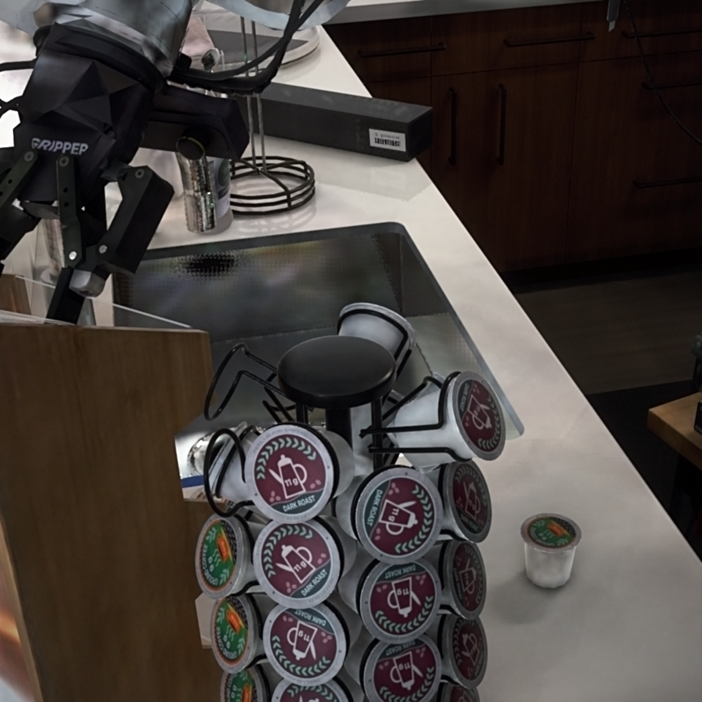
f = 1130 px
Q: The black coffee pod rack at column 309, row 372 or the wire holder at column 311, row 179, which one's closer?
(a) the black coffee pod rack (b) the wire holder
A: (a)
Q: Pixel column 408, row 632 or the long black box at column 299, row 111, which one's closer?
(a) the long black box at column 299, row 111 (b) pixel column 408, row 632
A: (b)
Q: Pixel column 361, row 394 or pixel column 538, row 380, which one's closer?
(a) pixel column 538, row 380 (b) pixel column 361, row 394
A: (b)
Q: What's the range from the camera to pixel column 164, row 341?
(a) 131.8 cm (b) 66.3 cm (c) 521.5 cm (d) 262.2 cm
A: (b)
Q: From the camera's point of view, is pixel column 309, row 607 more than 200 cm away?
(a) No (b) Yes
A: (a)
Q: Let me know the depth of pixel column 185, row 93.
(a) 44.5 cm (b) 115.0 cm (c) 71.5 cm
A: (c)
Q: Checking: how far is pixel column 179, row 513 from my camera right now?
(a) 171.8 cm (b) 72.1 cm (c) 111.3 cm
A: (b)
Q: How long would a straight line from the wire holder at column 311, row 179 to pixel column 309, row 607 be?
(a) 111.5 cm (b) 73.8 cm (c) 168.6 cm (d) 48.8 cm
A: (a)
